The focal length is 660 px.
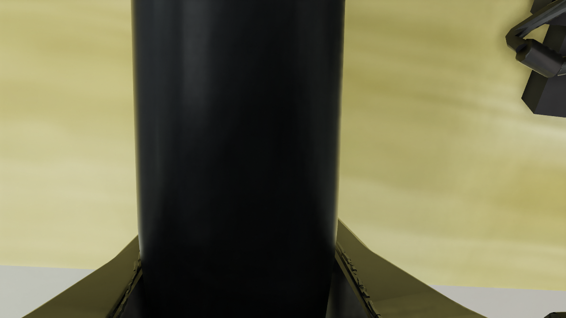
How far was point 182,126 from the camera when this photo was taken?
0.085 metres

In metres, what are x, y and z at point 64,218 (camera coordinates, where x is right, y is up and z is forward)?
(-0.083, -0.022, 0.247)

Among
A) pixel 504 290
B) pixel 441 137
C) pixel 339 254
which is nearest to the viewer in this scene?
pixel 339 254

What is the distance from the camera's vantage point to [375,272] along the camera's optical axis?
0.100m

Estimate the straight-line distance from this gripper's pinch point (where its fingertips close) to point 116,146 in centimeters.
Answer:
10.1

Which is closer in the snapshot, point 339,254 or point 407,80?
point 339,254

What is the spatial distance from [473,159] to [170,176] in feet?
0.588

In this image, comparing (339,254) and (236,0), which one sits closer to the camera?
(236,0)

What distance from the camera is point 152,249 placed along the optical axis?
9.4cm

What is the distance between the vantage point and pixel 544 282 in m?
0.281

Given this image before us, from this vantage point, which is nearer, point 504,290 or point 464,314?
point 464,314

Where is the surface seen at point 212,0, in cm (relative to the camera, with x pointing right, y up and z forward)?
(-0.8, 1.9, 7.9)

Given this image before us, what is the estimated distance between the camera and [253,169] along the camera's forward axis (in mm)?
87

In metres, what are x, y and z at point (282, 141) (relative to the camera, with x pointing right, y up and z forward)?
(0.000, 0.002, 0.086)

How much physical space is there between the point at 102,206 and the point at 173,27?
17.7cm

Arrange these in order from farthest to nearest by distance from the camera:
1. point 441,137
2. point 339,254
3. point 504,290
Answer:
point 504,290 → point 441,137 → point 339,254

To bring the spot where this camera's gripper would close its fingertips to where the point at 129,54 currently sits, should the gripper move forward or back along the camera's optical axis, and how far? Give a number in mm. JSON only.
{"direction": "forward", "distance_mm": 69}

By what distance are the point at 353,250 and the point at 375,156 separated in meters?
0.133

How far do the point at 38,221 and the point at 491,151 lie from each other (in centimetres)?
17.2

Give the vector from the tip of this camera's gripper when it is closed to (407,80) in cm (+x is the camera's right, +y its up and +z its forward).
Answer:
(5.2, 3.6, 8.0)

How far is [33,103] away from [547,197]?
7.64 inches

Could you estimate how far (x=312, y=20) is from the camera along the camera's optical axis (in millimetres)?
81

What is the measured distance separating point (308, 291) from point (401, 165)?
0.152 meters

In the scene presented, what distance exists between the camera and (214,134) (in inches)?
3.34

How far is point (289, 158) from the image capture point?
0.286ft

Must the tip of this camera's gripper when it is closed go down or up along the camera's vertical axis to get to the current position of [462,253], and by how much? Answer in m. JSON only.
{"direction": "down", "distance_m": 0.030}

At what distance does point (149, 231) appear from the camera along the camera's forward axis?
9.3 centimetres
